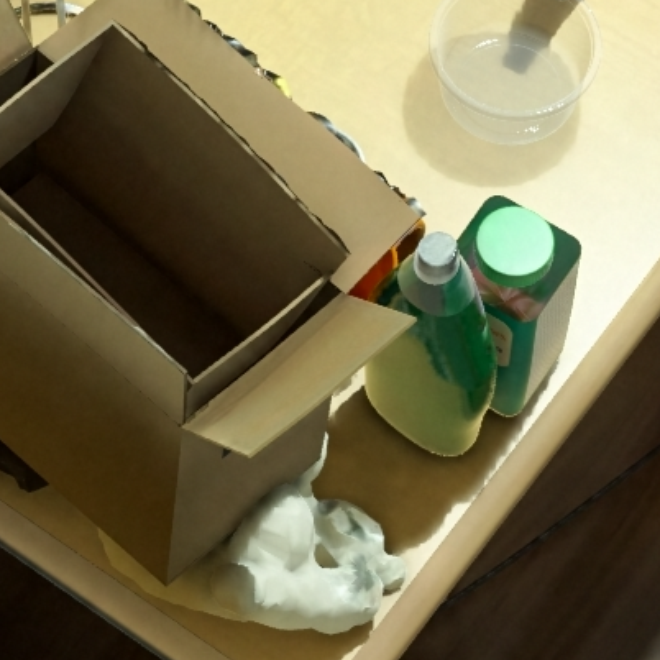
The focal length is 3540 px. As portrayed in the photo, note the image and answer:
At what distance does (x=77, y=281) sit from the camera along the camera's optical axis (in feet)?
7.71

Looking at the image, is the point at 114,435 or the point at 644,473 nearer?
the point at 114,435

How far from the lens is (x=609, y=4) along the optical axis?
2933 millimetres

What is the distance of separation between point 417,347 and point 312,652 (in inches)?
10.13

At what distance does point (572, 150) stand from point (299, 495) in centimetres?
42.3

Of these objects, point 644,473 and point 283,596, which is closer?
point 283,596

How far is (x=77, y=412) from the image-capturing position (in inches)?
98.30

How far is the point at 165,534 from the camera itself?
99.30 inches

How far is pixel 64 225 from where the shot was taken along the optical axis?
2634 mm

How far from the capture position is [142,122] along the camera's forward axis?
2490 mm

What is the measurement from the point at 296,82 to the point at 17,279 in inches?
20.86

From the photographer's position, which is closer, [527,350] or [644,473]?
[527,350]

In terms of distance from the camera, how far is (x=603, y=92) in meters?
2.90

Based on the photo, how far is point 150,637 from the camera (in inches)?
105.68

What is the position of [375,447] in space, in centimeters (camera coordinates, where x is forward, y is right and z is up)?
(275.4, 3.5, -9.1)

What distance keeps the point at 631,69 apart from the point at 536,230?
0.33m

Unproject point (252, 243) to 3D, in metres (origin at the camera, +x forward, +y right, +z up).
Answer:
(2.500, -0.055, 0.061)

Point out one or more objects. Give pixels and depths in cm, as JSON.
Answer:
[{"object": "plastic bowl", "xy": [539, 71], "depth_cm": 290.1}, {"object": "large open cardboard box", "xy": [15, 219], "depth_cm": 237.5}]
